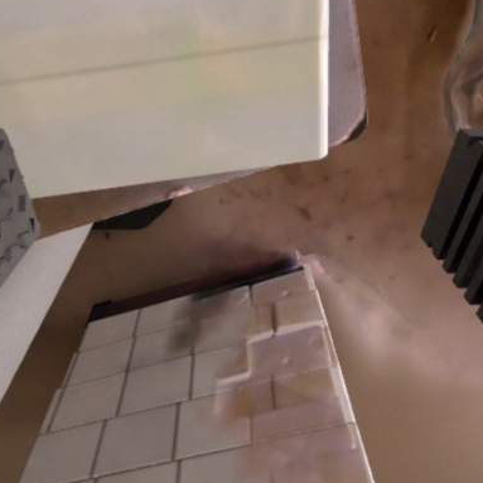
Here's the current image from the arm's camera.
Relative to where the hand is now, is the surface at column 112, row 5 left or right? left
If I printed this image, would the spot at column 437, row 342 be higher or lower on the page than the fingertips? lower
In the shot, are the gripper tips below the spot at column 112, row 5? yes
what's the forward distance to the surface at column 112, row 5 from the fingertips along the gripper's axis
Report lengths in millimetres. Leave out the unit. 161
